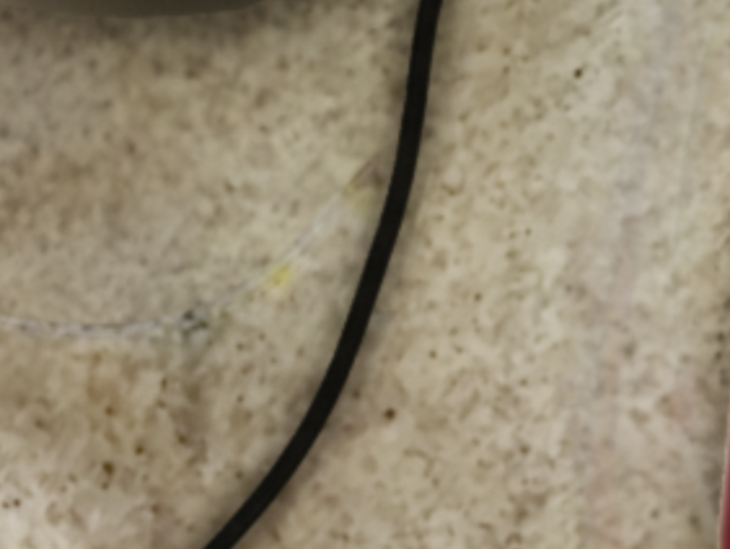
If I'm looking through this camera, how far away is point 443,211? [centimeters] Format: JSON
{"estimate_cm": 27.1}
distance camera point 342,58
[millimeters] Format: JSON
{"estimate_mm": 281}
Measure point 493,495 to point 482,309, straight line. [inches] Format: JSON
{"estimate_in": 1.9}
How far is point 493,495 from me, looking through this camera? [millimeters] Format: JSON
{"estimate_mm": 260}
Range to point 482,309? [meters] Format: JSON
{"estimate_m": 0.266}
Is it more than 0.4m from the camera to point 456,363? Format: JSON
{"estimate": false}
